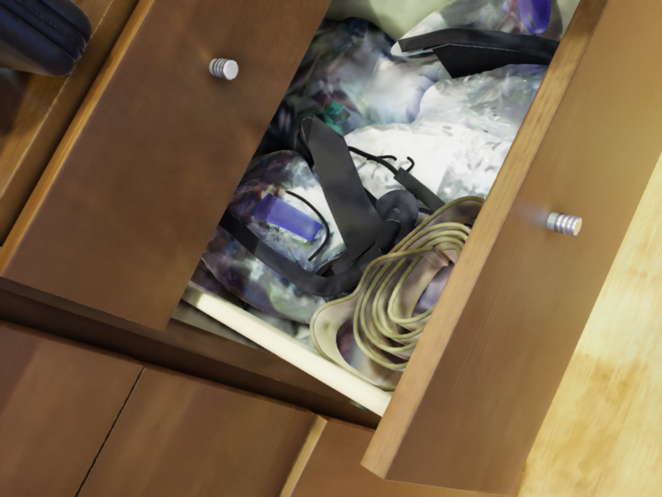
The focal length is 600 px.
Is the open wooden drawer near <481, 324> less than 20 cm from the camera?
Nope.
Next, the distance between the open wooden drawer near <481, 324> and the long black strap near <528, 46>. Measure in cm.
About 19.5 cm.
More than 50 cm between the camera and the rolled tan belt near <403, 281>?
Nope.
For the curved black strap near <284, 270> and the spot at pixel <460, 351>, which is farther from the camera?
The curved black strap near <284, 270>.
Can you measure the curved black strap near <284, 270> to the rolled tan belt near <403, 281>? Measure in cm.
About 11.2 cm.
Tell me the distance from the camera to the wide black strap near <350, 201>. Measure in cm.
About 43.3 cm.
